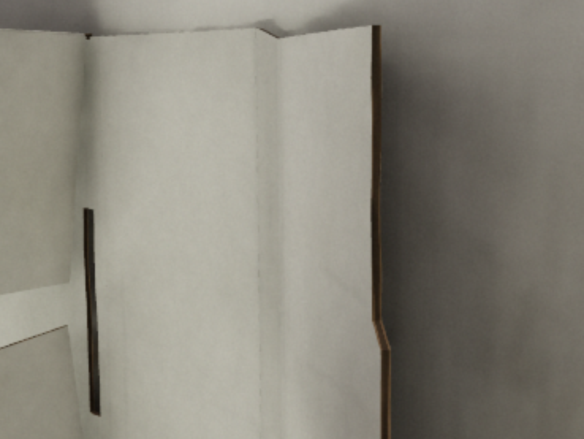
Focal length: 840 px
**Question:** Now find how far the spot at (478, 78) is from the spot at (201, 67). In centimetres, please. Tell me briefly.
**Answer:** 4.7 centimeters or so.

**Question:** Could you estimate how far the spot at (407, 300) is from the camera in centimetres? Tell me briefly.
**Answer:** 10.4 centimeters or so.

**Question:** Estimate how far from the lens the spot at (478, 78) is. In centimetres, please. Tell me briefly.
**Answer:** Maybe 9.2 centimeters.

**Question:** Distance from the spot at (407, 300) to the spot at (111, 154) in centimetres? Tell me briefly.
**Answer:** Close to 6.3 centimeters.

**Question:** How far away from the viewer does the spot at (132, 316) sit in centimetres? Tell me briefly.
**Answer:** Estimated at 14.4 centimeters.

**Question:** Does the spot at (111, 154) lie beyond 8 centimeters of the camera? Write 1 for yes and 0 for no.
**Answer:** 1

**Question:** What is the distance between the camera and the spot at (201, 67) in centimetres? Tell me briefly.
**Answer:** About 12.3 centimeters.

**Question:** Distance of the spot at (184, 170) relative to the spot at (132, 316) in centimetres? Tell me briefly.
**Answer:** 3.0 centimeters or so.

